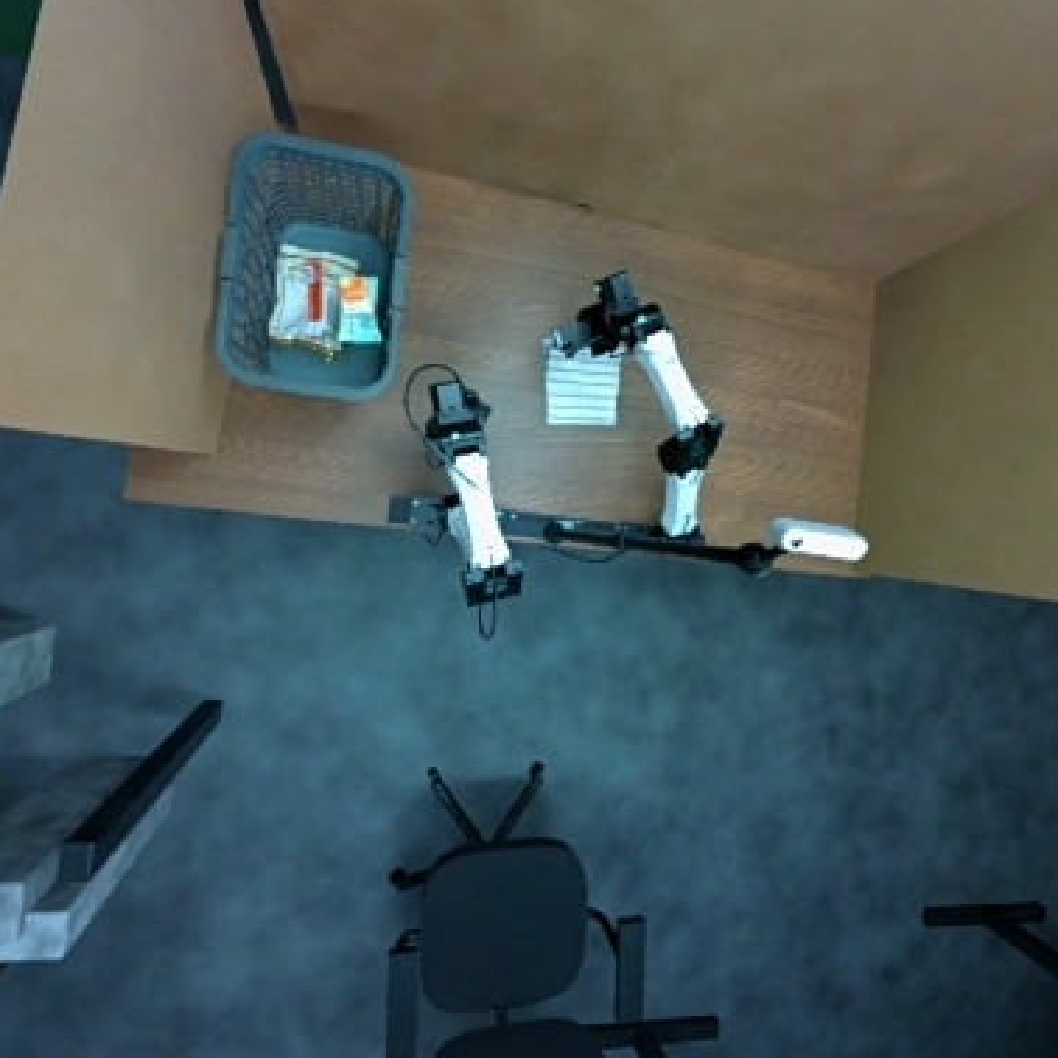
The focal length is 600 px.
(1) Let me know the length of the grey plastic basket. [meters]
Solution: 0.44 m
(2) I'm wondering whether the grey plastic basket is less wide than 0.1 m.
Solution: No
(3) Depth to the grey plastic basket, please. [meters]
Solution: 1.30 m
